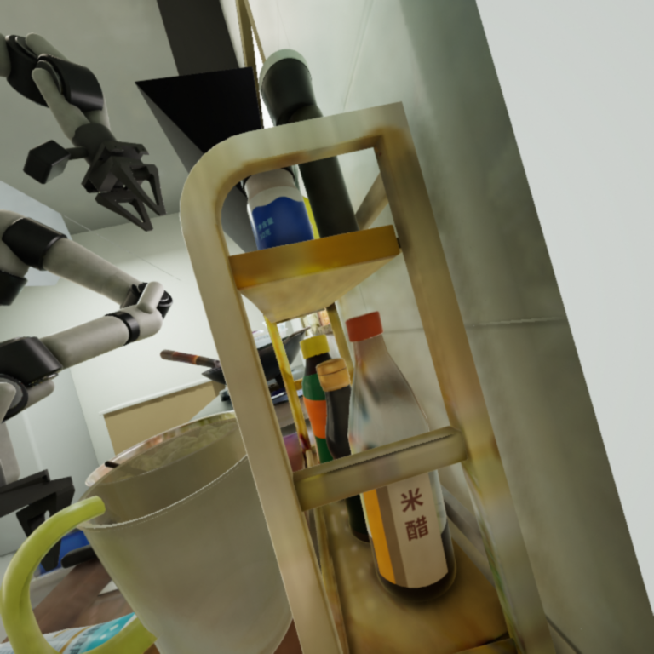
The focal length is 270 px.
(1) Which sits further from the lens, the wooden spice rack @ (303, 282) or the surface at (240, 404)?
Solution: the wooden spice rack @ (303, 282)
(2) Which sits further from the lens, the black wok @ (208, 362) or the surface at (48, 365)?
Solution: the black wok @ (208, 362)
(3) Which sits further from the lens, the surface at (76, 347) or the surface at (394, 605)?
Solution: the surface at (76, 347)
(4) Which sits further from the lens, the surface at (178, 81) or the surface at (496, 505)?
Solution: the surface at (178, 81)
